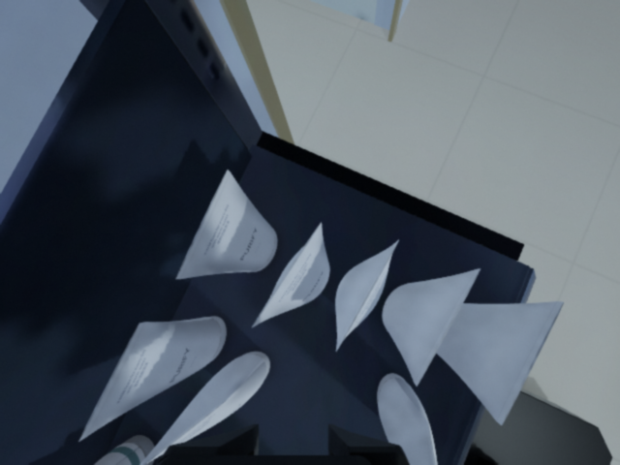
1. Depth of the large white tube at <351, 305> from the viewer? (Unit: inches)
I'd say 9.1 inches.
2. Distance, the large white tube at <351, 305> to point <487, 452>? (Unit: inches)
That's roughly 45.8 inches.
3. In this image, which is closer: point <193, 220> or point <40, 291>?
Going with point <40, 291>.
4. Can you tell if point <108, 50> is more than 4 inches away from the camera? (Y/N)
Y
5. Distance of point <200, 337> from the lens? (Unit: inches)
It's roughly 12.1 inches from the lens.
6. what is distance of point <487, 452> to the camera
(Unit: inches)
Around 42.0 inches.
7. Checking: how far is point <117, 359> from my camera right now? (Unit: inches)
Depth: 12.3 inches.
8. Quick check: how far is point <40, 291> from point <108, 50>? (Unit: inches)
I'd say 5.4 inches.
